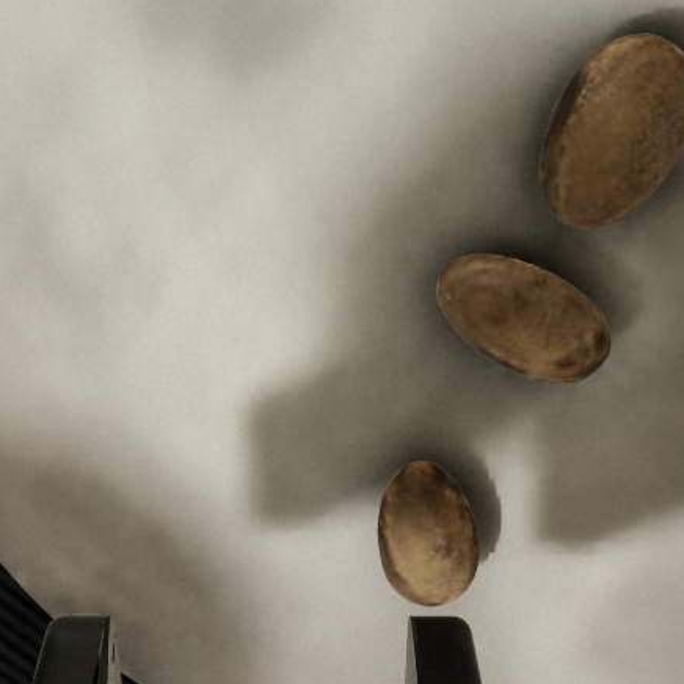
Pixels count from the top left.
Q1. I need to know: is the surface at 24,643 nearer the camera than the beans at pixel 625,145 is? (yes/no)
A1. No

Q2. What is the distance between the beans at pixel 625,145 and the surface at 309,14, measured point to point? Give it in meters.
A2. Somewhere around 0.035 m.

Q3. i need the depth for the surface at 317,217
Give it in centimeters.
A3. That's 13.7 cm.

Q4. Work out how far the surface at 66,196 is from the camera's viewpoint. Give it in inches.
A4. I'd estimate 5.3 in.

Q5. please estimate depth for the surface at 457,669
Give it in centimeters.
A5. 12.6 cm, roughly.

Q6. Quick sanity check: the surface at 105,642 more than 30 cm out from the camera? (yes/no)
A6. No

